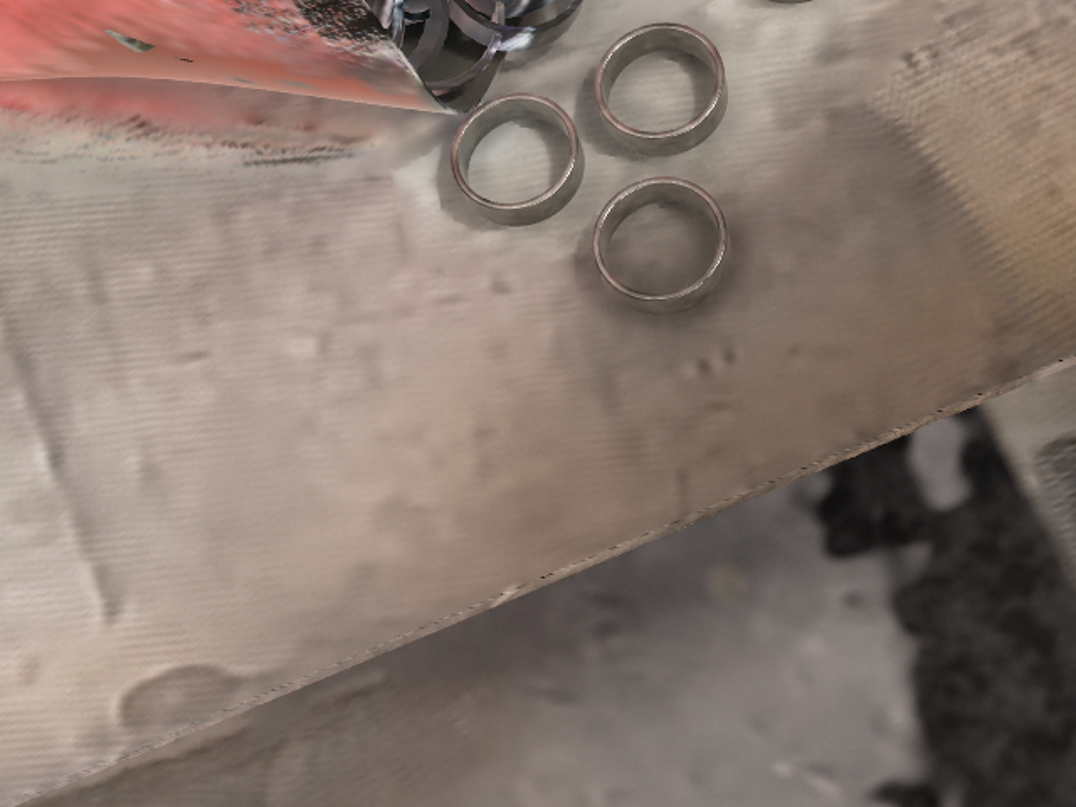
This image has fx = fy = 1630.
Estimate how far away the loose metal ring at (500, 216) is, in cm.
48.5
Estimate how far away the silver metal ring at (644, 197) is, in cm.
45.7
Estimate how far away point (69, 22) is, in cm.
44.2
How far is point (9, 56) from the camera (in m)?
0.481
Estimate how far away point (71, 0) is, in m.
0.426
